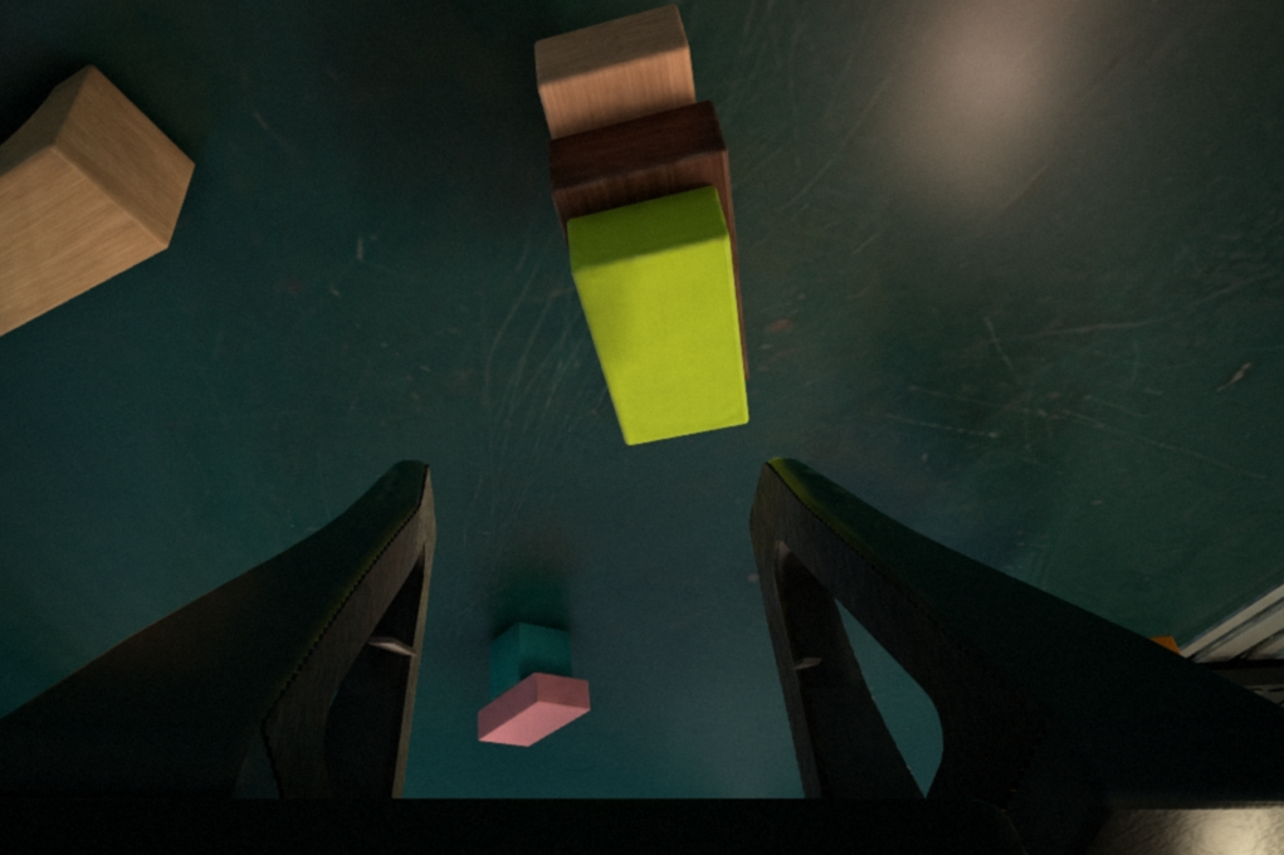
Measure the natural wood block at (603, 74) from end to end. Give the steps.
Physical size ≈ 2.4 cm
Endpoints: (538, 93), (688, 52)
Size in the image = √((688 − 538)² + (93 − 52)²) = 156 px
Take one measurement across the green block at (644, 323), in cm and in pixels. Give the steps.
Physical size ≈ 2.4 cm
Endpoints: (592, 336), (736, 302)
Size in the image = √((736 − 592)² + (336 − 302)²) = 148 px
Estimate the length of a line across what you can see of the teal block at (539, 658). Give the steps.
Physical size ≈ 4.0 cm
Endpoints: (490, 661), (572, 656)
Size in the image = √((572 − 490)² + (661 − 656)²) = 82 px
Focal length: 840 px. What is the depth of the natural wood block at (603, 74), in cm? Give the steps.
Depth = focal length × physical size ÷ size in the image = 840 × 2.4 ÷ 156 = 12.9 cm
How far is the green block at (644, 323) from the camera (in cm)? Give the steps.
Depth = focal length × physical size ÷ size in the image = 840 × 2.4 ÷ 148 = 13.6 cm
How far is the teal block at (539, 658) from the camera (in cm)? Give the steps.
Depth = focal length × physical size ÷ size in the image = 840 × 4.0 ÷ 82 = 41.0 cm
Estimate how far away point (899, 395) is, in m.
0.278
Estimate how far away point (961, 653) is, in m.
0.069
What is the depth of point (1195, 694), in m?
0.061
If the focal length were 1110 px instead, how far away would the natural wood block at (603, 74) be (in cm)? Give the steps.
Depth = focal length × physical size ÷ size in the image = 1110 × 2.4 ÷ 156 = 17.1 cm
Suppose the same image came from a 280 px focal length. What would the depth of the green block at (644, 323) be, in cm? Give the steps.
Depth = focal length × physical size ÷ size in the image = 280 × 2.4 ÷ 148 = 4.5 cm
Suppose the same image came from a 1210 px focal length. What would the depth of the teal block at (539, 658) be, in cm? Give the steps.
Depth = focal length × physical size ÷ size in the image = 1210 × 4.0 ÷ 82 = 59.0 cm
